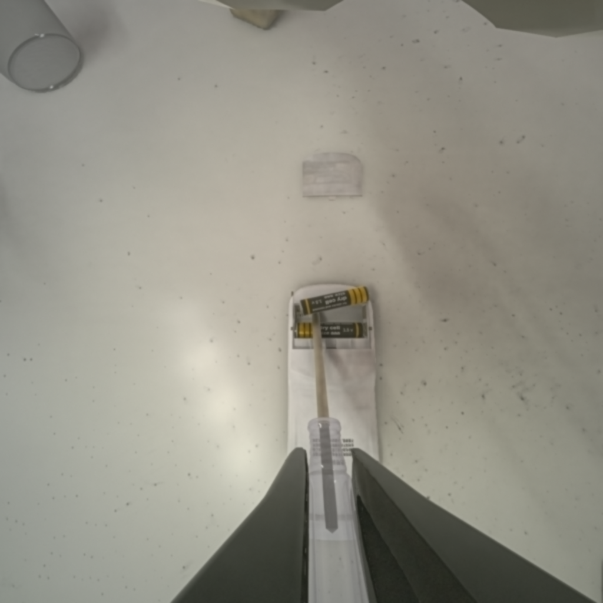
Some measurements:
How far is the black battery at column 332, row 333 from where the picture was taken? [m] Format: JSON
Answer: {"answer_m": 0.121}
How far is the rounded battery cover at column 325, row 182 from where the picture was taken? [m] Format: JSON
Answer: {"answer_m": 0.155}
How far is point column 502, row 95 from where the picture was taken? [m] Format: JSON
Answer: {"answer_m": 0.170}
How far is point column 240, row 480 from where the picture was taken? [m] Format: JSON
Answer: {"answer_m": 0.124}
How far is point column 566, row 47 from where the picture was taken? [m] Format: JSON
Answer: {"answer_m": 0.178}
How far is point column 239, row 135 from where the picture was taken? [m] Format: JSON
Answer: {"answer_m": 0.166}
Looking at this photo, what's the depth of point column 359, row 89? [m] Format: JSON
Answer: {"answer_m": 0.172}
